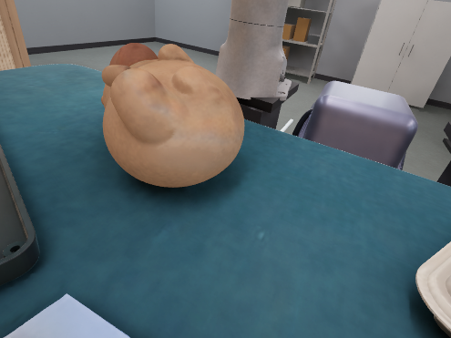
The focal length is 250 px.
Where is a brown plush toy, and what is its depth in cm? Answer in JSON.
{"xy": [151, 103], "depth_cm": 18.7}
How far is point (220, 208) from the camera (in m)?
0.252
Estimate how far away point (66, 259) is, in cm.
18.6
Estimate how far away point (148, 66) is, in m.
0.237
